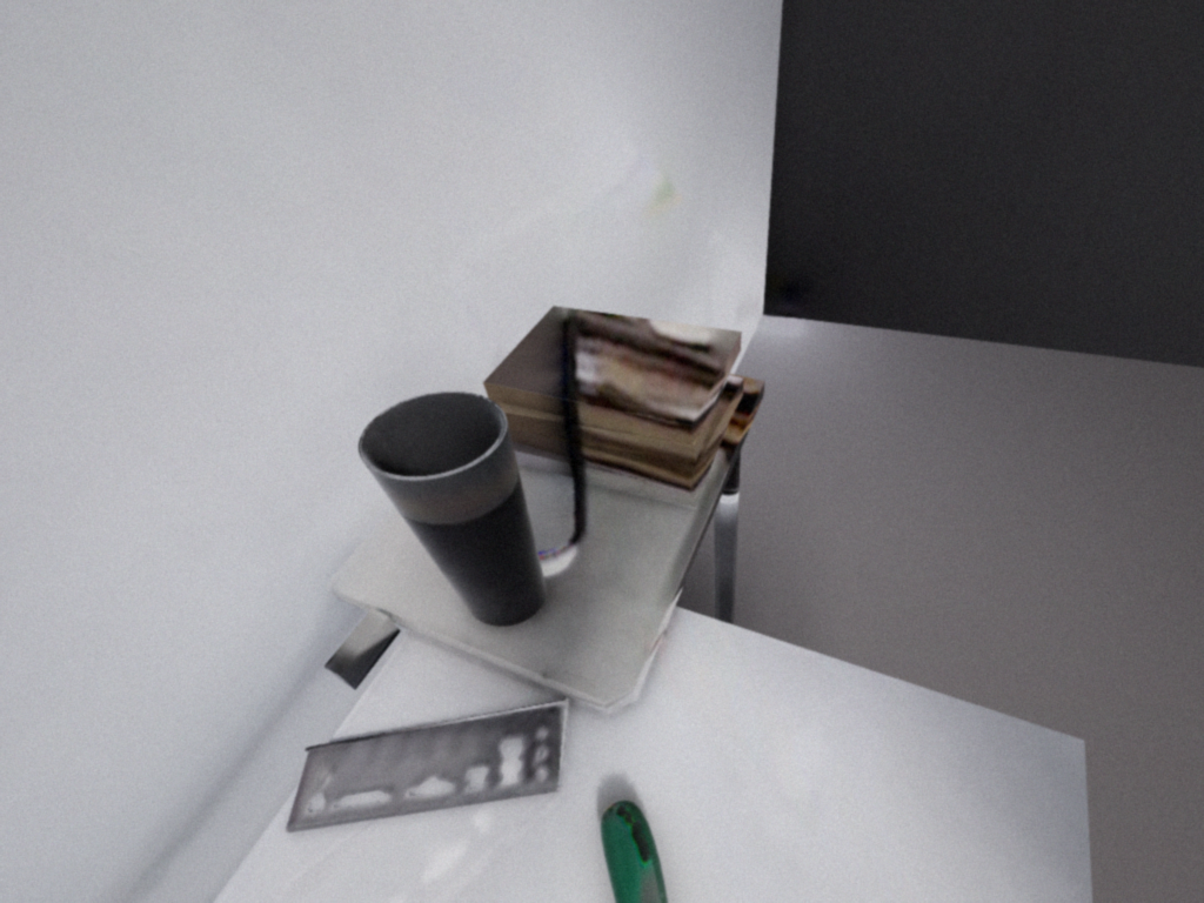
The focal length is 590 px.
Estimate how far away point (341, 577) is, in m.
0.456
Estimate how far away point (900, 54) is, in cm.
134.9
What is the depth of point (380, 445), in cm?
33.4
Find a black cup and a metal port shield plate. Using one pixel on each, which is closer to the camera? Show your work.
Black cup: at (430, 486), depth: about 29.2 cm
Metal port shield plate: at (409, 751), depth: about 37.4 cm
Compare the depths: 29.2 < 37.4
Answer: black cup
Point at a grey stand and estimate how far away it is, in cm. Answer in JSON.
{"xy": [599, 622], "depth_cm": 40.1}
